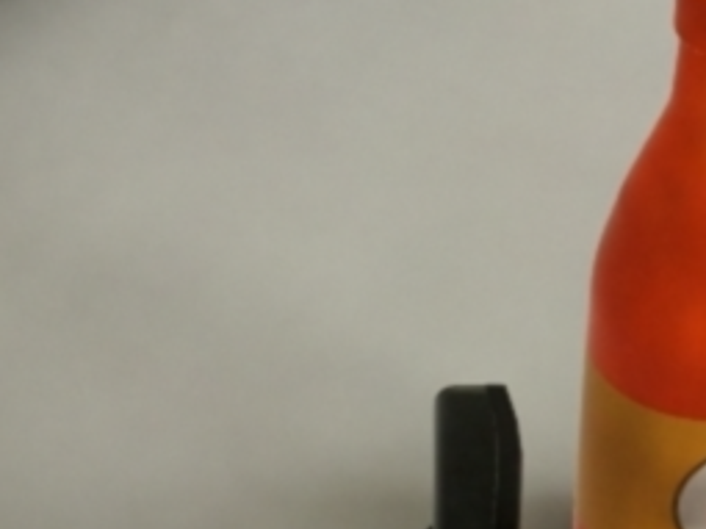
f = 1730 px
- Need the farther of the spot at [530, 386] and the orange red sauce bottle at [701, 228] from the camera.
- Farther: the spot at [530, 386]
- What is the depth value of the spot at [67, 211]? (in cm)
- I'd estimate 35.0 cm.
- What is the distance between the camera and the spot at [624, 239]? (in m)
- 0.221 m, roughly.
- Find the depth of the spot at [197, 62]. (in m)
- Approximately 0.392 m.
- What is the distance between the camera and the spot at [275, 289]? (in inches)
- Around 12.9 in.
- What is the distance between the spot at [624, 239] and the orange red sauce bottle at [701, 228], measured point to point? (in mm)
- My estimate is 12 mm.
